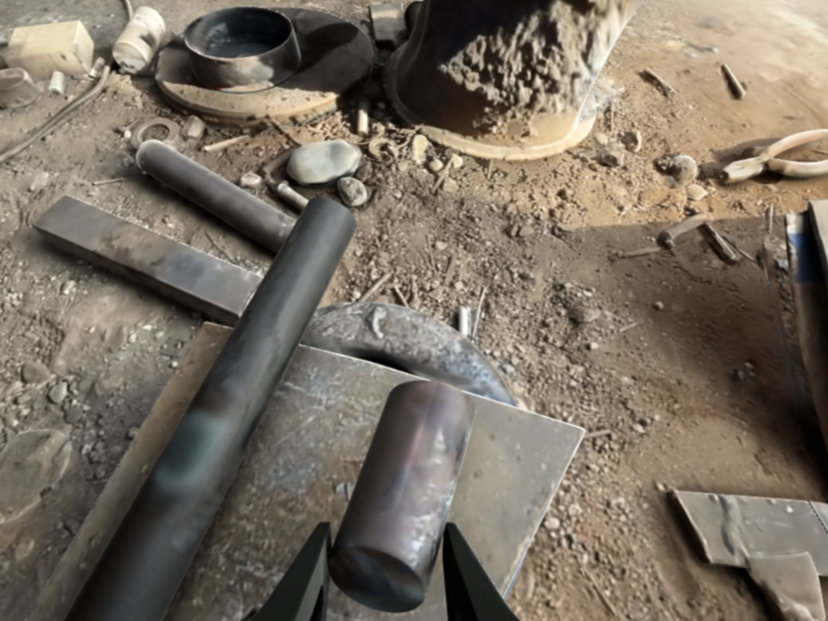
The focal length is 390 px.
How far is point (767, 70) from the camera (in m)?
0.508
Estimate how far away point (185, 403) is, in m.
0.170
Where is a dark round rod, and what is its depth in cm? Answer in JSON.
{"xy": [207, 188], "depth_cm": 35.0}
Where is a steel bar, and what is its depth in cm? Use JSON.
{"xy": [216, 289], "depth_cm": 30.1}
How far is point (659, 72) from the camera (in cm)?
49.7
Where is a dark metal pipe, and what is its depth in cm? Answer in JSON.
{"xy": [290, 294], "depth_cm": 16.2}
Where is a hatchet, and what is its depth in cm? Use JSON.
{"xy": [717, 522], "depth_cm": 24.3}
